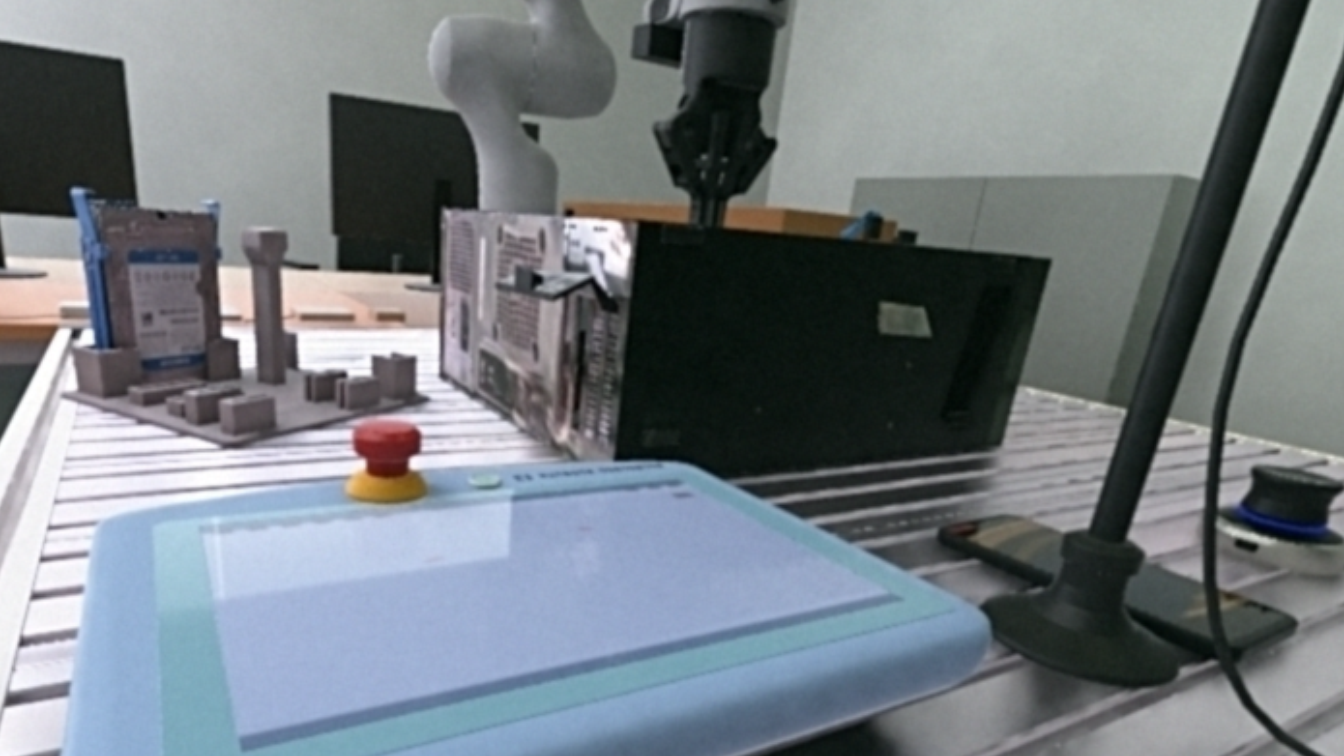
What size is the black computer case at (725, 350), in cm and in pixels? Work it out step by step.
Physical size ≈ 54.6 cm
Opposite edges: (439, 321), (1018, 380)
Size in pixels = √((1018 − 439)² + (380 − 321)²) = 582 px
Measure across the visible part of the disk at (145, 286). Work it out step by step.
Physical size ≈ 10.5 cm
Opposite edges: (87, 289), (218, 283)
Size in pixels = √((218 − 87)² + (289 − 283)²) = 131 px
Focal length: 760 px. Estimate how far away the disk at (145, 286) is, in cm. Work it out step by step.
Depth = focal length × physical size ÷ size in pixels = 760 × 10.5 ÷ 131 = 60.9 cm
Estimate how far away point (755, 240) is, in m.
0.511
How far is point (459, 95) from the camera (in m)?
1.000
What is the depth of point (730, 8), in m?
0.594
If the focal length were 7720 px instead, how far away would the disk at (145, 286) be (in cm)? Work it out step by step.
Depth = focal length × physical size ÷ size in pixels = 7720 × 10.5 ÷ 131 = 618.8 cm
